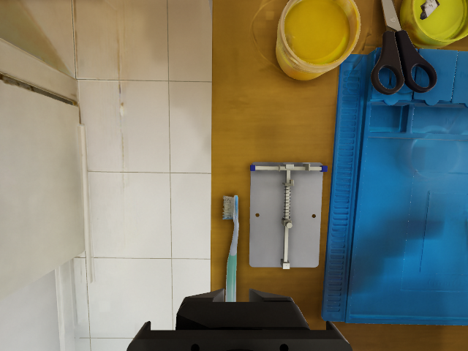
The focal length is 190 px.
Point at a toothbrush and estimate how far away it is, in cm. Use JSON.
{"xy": [231, 284], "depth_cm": 21.2}
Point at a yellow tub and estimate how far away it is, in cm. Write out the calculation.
Location: (312, 31)
Edge pixels: (277, 40), (357, 40)
Apparent size = 357 - 277 = 80 px
Actual size ≈ 6.9 cm
Depth = focal length * actual size / apparent size = 190 * 6.9 / 80 = 16.4 cm
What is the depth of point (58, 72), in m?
0.801
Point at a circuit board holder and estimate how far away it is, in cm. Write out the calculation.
Location: (296, 202)
Edge pixels: (287, 268), (288, 162)
Apparent size = sqrt((288 - 287)^2 + (268 - 162)^2) = 106 px
Actual size ≈ 11.8 cm
Depth = focal length * actual size / apparent size = 190 * 11.8 / 106 = 21.2 cm
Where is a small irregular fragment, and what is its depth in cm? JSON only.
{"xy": [427, 10], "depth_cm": 19.9}
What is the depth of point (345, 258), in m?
0.221
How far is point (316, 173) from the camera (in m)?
0.214
